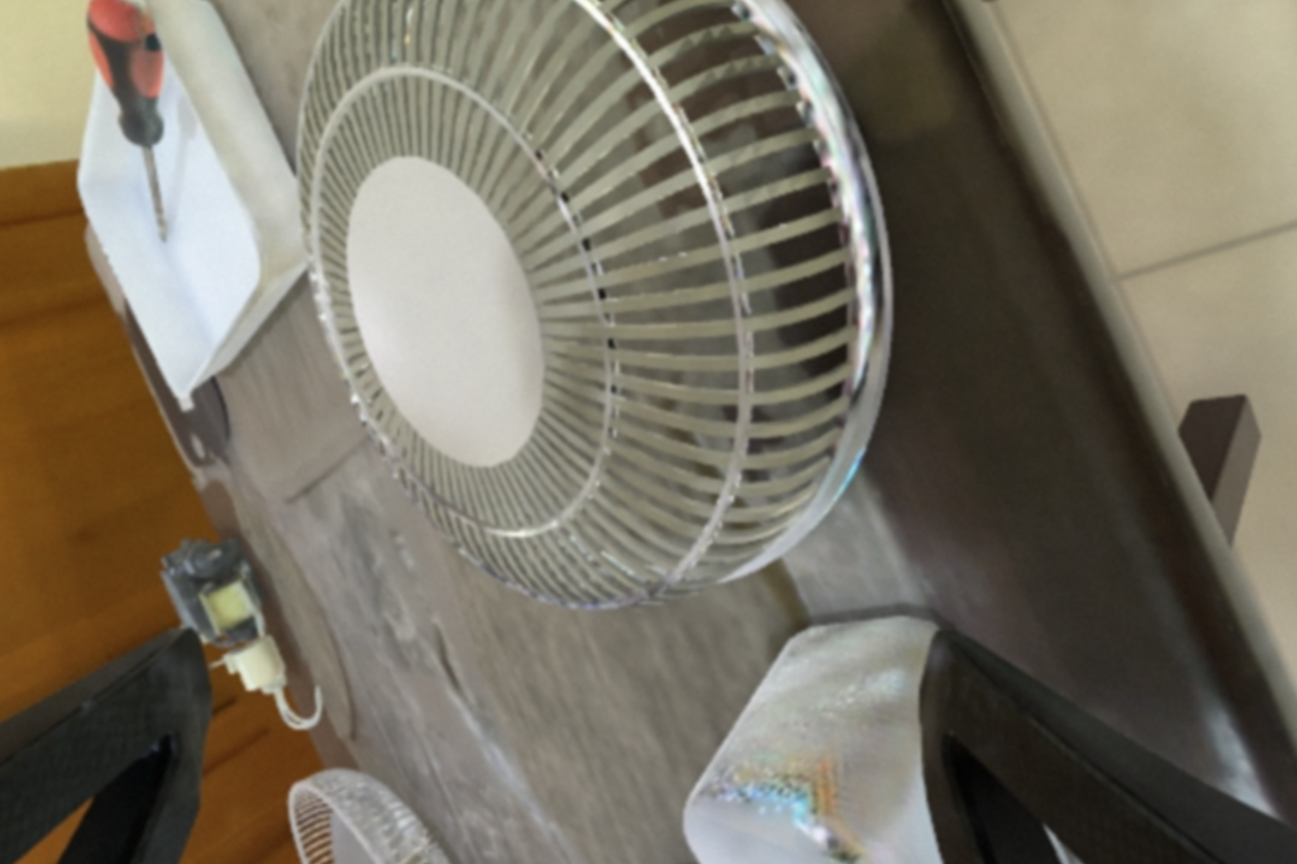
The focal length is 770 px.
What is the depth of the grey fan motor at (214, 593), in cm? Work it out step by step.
Physical size ≈ 12.6 cm
Edges: (193, 539), (253, 690)
Size in pixels = √((253 − 193)² + (690 − 539)²) = 162 px
Distance = focal length × physical size ÷ size in pixels = 770 × 12.6 ÷ 162 = 59.9 cm
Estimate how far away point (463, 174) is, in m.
0.185
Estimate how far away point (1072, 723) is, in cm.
7.8
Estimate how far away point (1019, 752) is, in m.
0.079
